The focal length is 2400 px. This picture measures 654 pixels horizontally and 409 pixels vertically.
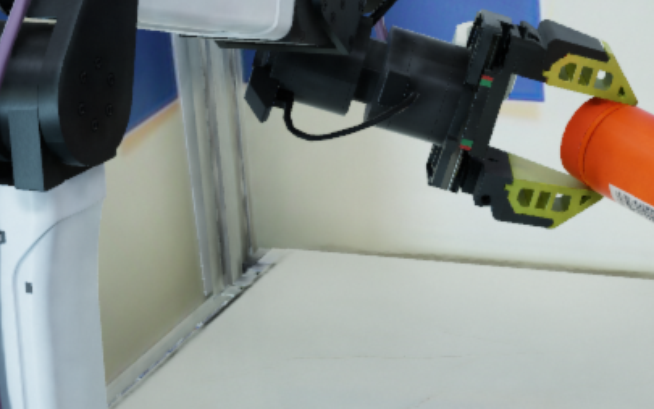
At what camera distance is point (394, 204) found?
74.12 inches

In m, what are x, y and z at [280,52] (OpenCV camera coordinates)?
(-0.026, -0.083, 1.312)

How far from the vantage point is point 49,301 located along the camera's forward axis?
1.056m

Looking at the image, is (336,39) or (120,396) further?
(120,396)

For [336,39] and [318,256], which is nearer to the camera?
[336,39]

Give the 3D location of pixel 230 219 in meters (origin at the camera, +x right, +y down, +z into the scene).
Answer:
(-0.077, 0.012, 1.906)

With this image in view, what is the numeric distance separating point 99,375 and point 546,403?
0.575 m

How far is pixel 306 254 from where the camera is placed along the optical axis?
1906 mm

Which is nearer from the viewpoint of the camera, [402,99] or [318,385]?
[402,99]

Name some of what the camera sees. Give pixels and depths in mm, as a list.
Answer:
- orange container [599, 107]: 1331 mm

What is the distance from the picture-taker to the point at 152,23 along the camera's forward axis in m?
1.140

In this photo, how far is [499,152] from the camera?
1378mm

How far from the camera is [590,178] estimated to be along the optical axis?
1327mm

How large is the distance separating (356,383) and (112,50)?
2.166 feet

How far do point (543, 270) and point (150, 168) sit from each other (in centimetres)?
31.0

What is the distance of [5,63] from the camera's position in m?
1.025

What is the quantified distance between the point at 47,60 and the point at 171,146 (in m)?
0.853

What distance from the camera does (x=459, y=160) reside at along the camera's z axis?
52.28 inches
